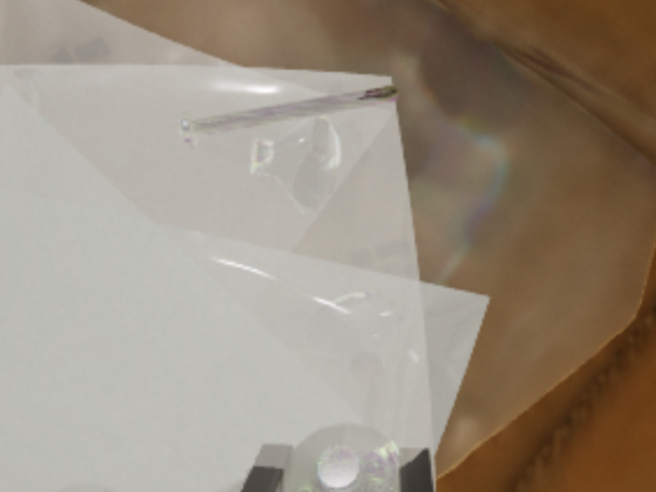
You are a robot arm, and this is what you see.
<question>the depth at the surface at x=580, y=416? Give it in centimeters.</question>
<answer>The surface at x=580, y=416 sits about 27.6 centimeters away.</answer>
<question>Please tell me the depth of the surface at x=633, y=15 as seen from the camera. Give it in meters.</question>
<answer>Its depth is about 0.095 meters.</answer>
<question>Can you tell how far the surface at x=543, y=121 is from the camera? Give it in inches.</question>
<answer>Roughly 7.2 inches.</answer>
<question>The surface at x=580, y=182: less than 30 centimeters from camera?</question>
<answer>Yep.</answer>
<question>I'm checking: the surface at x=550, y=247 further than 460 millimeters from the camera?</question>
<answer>Nope.</answer>
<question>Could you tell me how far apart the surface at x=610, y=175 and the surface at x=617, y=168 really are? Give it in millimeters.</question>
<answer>Straight line: 3 millimeters.</answer>
